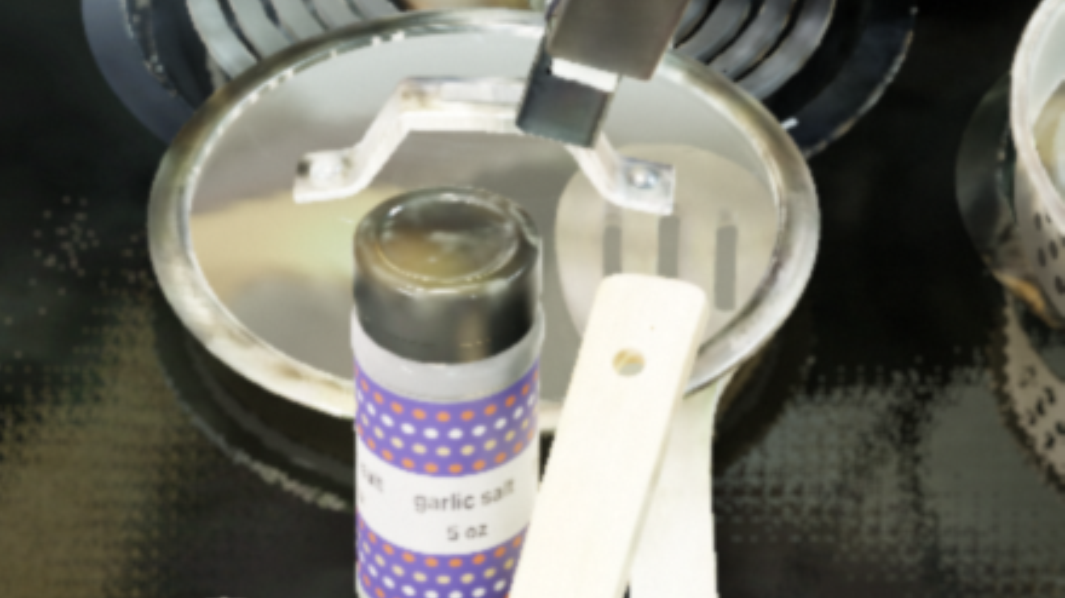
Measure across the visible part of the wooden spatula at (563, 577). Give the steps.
Actual size ≈ 2.4 cm
Edges: (518, 564), (623, 596)
Apparent size = √((623 − 518)² + (596 − 564)²) = 110 px
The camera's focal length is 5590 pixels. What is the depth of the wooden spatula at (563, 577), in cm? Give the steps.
Distance from the camera = focal length × actual size ÷ apparent size = 5590 × 2.4 ÷ 110 = 122.0 cm
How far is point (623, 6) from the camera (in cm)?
134.6
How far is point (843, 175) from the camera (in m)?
1.517
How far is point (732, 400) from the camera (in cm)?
144.1
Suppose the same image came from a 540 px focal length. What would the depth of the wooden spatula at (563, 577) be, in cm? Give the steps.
Distance from the camera = focal length × actual size ÷ apparent size = 540 × 2.4 ÷ 110 = 11.8 cm
